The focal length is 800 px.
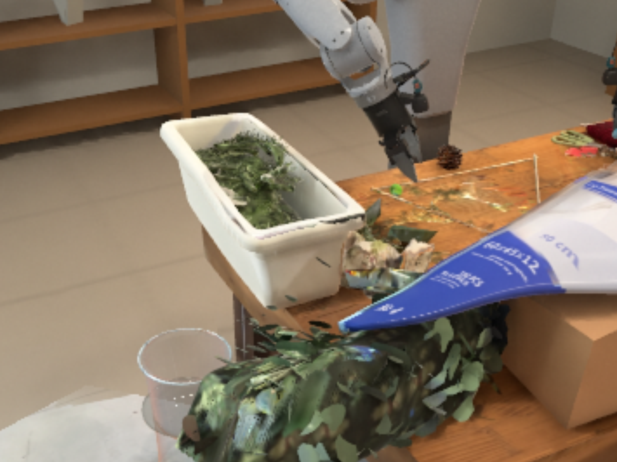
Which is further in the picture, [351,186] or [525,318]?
[351,186]

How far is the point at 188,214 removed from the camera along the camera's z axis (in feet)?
11.12

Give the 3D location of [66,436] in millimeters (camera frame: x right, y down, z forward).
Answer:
(-687, 587, 2207)

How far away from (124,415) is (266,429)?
141.7cm

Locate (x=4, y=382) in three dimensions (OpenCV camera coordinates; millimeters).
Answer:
(-947, 474, 2404)

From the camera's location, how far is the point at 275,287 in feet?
4.38

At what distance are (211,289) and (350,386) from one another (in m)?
1.89

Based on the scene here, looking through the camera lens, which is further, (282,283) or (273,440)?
(282,283)

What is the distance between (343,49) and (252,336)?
693 mm

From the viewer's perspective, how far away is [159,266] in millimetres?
3017

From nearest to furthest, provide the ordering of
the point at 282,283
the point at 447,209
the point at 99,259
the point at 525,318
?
1. the point at 525,318
2. the point at 282,283
3. the point at 447,209
4. the point at 99,259

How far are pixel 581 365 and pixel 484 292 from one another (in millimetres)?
156

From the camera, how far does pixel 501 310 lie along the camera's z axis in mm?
1196

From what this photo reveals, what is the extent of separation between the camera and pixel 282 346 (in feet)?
3.57

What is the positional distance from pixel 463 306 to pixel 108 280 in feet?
6.82

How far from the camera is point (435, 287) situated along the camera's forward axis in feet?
3.72

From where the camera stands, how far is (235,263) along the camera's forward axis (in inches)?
56.95

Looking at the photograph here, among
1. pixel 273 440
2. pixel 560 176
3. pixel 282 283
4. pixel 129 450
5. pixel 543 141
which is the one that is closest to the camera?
pixel 273 440

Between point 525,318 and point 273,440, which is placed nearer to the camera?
point 273,440

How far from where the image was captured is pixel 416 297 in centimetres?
111.8

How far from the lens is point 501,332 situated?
118.3cm

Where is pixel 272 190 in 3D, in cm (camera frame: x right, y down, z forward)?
(-6.7, -7.4, 144.3)

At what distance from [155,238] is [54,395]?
976 mm
